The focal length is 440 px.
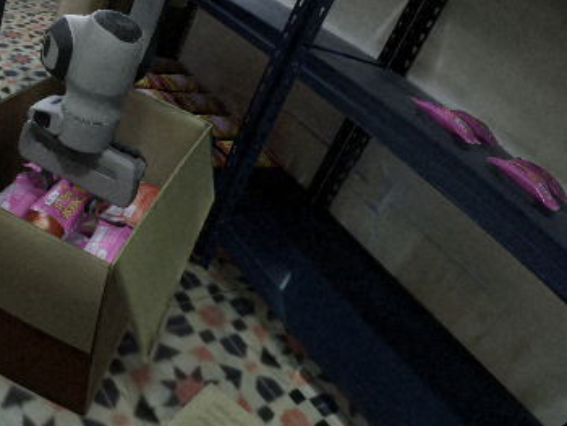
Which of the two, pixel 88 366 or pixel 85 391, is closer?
pixel 88 366

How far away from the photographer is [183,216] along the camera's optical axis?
0.67 metres

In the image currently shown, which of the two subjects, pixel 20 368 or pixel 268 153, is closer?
pixel 20 368

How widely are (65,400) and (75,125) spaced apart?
42.4 cm

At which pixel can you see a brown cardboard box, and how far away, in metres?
(7, 279), 0.455 metres

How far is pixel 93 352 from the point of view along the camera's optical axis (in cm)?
51.6

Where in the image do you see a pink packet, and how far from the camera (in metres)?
(443, 117), 0.657 metres

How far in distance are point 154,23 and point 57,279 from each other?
1.261 feet

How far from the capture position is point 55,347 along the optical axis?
1.712 ft

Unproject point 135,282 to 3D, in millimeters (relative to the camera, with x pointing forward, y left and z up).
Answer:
(491, 174, -82)

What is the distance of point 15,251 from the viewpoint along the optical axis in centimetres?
43.5

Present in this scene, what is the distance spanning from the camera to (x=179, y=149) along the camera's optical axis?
32.87 inches

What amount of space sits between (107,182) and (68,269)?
18.4cm

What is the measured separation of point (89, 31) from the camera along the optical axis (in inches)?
18.42

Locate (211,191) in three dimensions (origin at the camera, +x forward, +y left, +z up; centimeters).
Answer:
(85.1, 14.1, 4.1)

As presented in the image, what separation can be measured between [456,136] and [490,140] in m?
0.14

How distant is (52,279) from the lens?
0.45m

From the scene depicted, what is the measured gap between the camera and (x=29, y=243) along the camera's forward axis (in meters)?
0.43

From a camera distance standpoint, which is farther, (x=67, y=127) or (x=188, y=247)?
(x=188, y=247)
